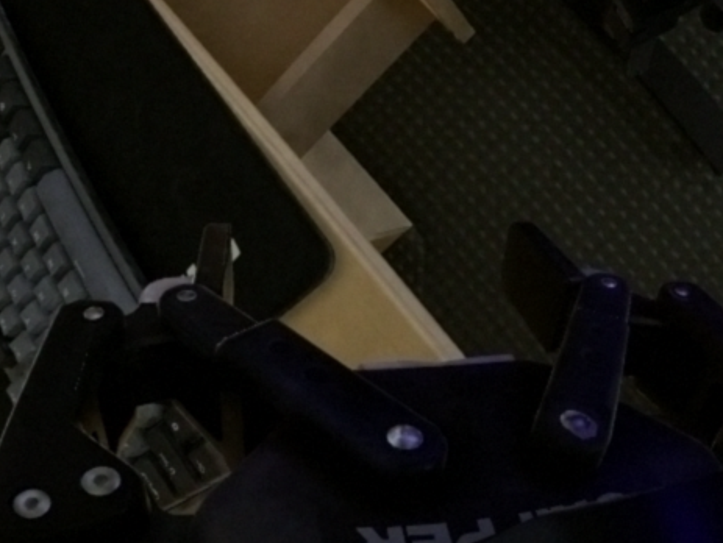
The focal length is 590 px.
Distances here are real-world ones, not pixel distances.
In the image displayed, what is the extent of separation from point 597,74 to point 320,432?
37.84 inches

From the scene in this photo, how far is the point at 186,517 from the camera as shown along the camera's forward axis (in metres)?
0.076

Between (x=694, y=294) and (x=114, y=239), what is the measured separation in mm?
265

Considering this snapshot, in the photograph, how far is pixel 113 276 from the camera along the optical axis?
11.15 inches

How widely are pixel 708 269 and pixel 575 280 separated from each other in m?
0.897

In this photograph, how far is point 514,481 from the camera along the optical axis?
7.9 centimetres

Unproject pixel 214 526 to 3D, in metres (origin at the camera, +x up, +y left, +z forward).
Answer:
(-0.033, 0.018, 0.069)

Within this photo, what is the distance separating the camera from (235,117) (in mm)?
271

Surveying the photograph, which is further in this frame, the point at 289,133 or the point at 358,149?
the point at 358,149

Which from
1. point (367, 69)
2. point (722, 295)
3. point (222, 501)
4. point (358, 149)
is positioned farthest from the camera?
point (358, 149)

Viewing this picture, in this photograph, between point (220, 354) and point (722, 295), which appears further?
point (722, 295)

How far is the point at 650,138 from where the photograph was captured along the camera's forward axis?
87.1cm

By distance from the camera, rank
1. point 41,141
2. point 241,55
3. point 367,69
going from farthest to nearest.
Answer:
point 241,55, point 367,69, point 41,141

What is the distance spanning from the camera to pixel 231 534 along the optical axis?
0.221 ft

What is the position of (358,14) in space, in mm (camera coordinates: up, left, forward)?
(146, 0, 315)

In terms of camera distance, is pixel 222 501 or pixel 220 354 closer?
pixel 222 501

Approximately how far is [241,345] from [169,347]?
0.025m

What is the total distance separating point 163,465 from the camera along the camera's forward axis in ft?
0.923

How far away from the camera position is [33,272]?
296mm

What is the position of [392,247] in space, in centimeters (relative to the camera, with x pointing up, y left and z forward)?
(4.3, -5.6, 105.7)

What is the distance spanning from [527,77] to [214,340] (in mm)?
944

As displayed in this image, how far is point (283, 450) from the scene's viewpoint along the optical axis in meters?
0.082

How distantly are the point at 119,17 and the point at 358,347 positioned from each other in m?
0.222
